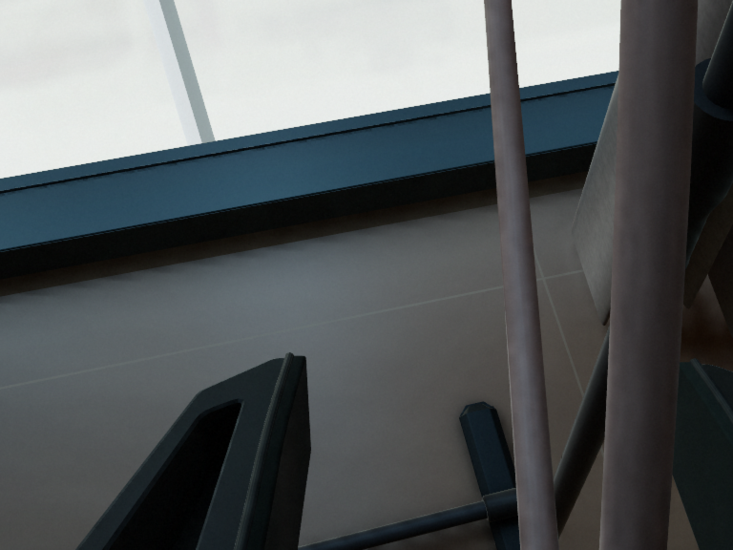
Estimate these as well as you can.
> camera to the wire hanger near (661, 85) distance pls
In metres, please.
0.046 m
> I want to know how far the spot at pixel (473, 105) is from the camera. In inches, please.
47.0 in
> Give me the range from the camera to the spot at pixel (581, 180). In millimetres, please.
1205 mm
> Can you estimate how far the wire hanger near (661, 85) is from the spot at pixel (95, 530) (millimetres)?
44 mm
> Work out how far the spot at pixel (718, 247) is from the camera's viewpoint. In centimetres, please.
98.0 cm
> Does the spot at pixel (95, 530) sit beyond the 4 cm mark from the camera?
yes
